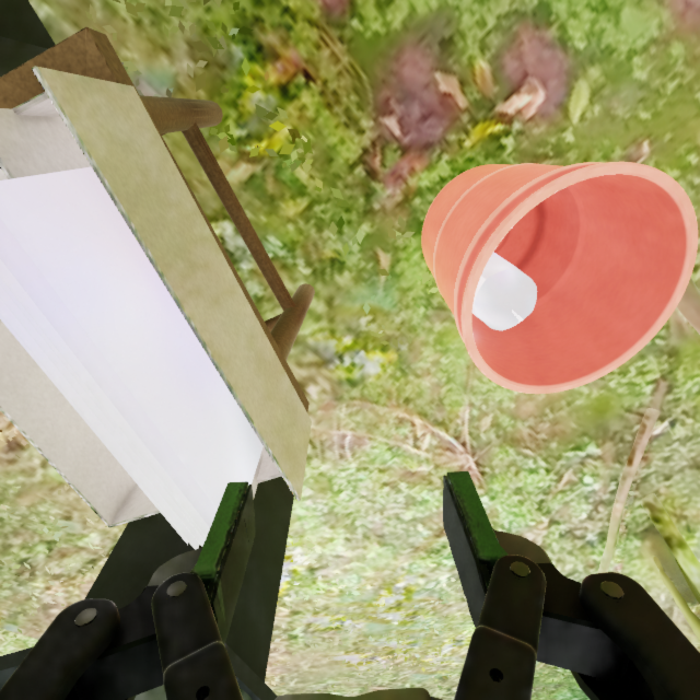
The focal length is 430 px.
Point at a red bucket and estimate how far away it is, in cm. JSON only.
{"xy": [587, 304], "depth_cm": 61.4}
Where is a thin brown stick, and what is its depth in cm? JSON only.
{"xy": [644, 434], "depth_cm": 96.3}
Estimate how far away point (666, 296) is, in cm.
51.9
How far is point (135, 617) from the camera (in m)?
0.102
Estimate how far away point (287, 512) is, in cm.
59.0
